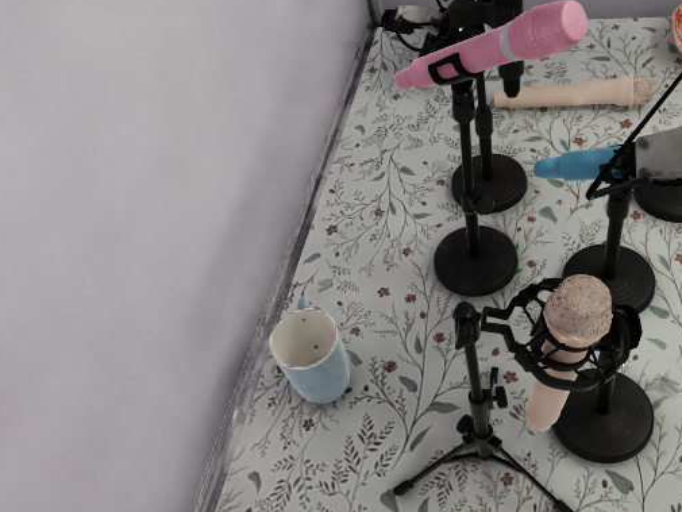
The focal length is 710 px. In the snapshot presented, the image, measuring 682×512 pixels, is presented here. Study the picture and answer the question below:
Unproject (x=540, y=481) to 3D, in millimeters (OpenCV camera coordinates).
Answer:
(222, 250, 789)

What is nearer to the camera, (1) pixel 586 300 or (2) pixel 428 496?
(1) pixel 586 300

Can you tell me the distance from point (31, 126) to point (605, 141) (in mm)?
817

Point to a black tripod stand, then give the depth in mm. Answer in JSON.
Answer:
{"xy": [477, 428], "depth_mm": 743}

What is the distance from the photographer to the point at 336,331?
83.2 centimetres

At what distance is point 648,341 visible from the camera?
0.863m

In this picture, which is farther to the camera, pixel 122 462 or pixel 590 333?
pixel 122 462

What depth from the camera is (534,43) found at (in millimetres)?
631

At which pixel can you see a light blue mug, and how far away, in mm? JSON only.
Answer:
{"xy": [304, 334], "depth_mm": 895}

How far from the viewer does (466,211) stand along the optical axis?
2.912ft

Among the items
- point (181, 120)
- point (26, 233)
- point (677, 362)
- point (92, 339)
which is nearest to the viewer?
point (26, 233)

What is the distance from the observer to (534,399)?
0.657m

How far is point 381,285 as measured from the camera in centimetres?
99.8

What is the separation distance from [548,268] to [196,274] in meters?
0.464

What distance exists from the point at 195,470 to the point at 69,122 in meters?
0.458

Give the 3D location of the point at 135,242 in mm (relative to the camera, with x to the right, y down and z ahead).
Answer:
(-207, -14, 719)

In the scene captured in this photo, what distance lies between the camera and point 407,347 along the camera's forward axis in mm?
928

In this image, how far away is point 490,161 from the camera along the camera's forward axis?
1.017m

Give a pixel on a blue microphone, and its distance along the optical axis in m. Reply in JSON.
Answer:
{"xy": [577, 166], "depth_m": 0.770}

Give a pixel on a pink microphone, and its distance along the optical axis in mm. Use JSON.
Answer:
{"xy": [499, 47], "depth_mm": 666}

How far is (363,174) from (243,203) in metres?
0.261
